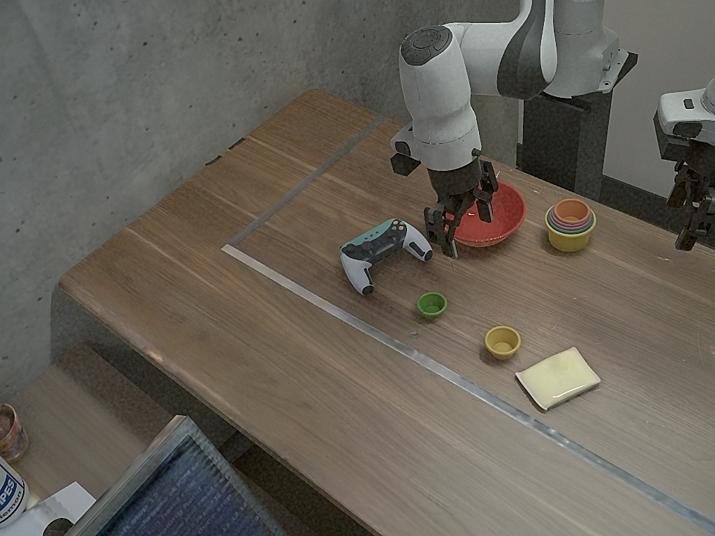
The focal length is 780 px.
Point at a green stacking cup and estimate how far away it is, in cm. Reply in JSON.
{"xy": [428, 300], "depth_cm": 132.1}
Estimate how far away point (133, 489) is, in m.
0.813
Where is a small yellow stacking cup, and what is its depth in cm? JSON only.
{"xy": [507, 342], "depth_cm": 125.2}
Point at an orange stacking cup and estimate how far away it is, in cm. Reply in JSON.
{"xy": [575, 215], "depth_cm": 137.4}
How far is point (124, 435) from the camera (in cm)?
144.0
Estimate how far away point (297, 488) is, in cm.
211.7
